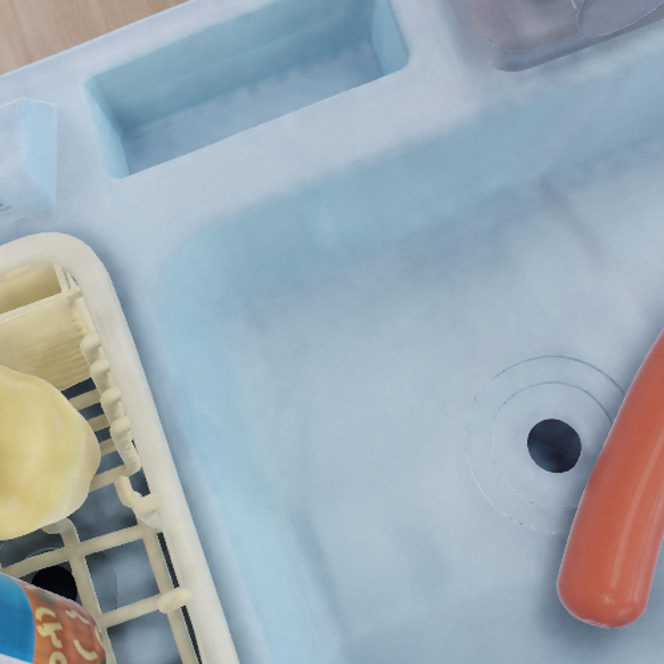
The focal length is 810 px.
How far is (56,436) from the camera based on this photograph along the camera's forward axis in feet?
0.660

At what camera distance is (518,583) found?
26.2cm

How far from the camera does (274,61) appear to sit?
27.9cm

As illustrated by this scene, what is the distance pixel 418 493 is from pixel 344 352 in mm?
55

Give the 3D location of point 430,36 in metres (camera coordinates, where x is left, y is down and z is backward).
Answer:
(-0.028, -0.084, -0.247)

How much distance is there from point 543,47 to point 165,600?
0.181m

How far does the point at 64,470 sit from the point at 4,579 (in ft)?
0.131

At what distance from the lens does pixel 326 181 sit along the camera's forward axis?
24.2 centimetres

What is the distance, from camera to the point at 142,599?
26.2cm

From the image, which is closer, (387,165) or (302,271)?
(387,165)

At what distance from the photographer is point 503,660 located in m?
0.256

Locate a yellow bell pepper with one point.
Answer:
(17, 442)

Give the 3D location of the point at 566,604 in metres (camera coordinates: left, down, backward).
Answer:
(-0.070, 0.083, -0.240)

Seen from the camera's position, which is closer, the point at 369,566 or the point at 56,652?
the point at 56,652

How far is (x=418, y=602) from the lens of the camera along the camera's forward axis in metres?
0.262

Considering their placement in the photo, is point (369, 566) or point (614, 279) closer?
point (369, 566)

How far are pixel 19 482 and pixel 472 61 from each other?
171mm

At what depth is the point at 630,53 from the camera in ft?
0.804
